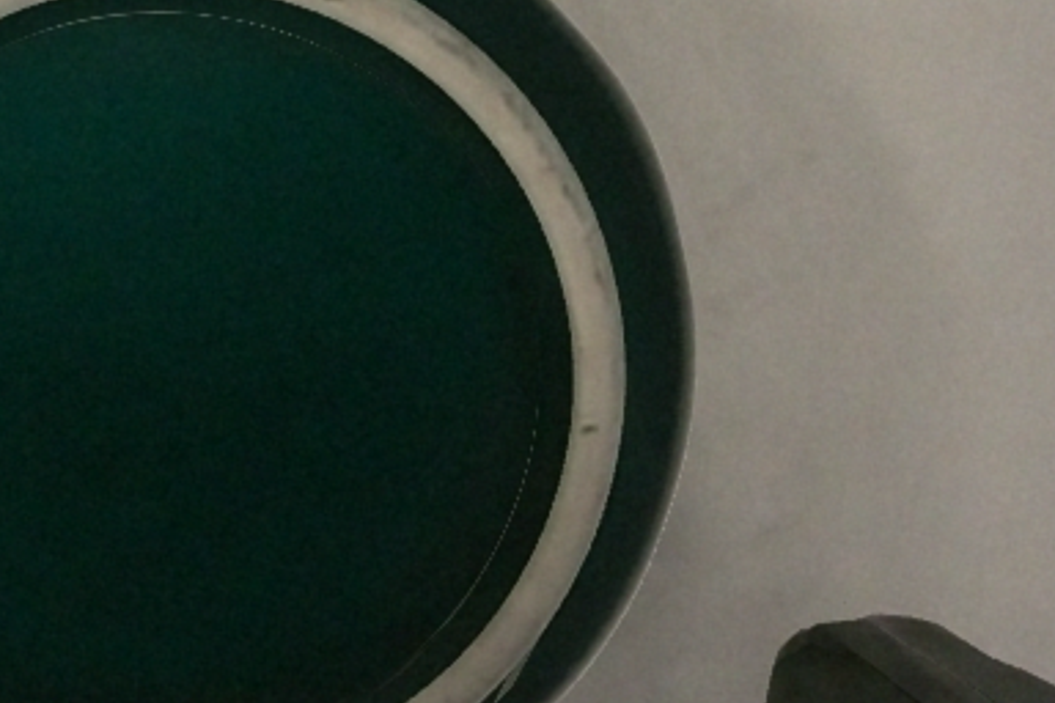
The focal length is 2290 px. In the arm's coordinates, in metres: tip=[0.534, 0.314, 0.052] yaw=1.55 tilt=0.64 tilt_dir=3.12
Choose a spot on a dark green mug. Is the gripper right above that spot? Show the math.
Dark green mug: at (70, 135)
Spot straight below the gripper: (125, 494)
Error right in the image ≈ -0.003 m
Error up in the image ≈ 0.028 m
Image right, in the arm's axes = (cos(yaw), sin(yaw)) = (cos(1.55), sin(1.55)) = (0.021, 1.000)
Image up, in the arm's axes = (-sin(yaw), cos(yaw)) = (-1.000, 0.021)
Move = error right * image right + error up * image up = -0.003 * (0.021, 1.000) + 0.028 * (-1.000, 0.021) = (-0.028, -0.002) m
Goal = tip + move = (0.534, 0.314) + (-0.028, -0.002) = (0.506, 0.312) m
Distance to move = sqrt((-0.028)^2 + (-0.002)^2) = 0.028 m
Lined up (within 0.02 m)? 0.028 >= 0.02, so no
